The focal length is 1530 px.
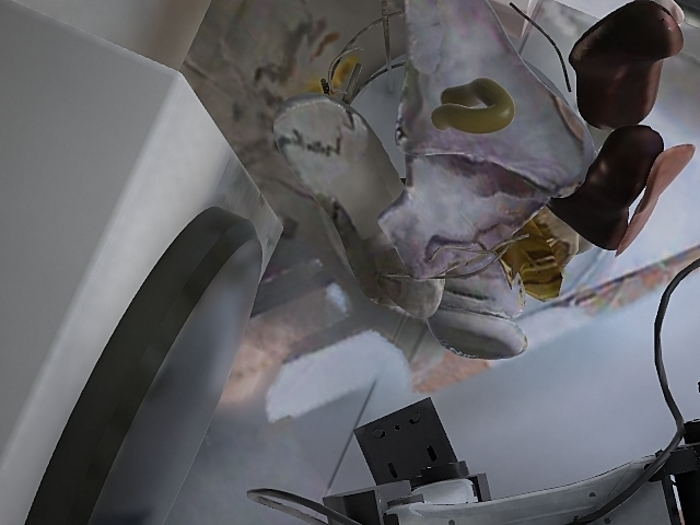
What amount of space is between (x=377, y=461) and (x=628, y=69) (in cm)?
47.9

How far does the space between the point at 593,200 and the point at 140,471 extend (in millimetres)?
515

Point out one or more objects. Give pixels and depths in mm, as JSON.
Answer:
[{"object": "slipper", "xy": [605, 184], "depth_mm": 1485}]

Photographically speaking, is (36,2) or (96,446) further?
(36,2)

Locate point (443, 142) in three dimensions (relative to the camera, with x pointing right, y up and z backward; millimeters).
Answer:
(94, 120, -1534)

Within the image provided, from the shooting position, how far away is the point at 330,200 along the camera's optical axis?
5.065ft

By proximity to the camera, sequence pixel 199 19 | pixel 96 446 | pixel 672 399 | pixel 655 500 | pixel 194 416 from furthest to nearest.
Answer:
pixel 199 19, pixel 194 416, pixel 96 446, pixel 672 399, pixel 655 500

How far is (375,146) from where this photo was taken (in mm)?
1588

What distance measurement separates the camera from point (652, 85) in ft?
5.32

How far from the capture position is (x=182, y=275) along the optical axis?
138.2 centimetres

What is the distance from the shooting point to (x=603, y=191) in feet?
4.90

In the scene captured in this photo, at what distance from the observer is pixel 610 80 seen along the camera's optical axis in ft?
5.23

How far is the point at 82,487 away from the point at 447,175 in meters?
0.49

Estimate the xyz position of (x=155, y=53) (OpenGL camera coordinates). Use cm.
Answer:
(-24.6, 26.5, -193.9)

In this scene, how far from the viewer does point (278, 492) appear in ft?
3.31

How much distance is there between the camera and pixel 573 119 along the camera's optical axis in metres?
1.51

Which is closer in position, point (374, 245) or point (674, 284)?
point (674, 284)

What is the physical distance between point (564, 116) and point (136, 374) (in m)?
0.50
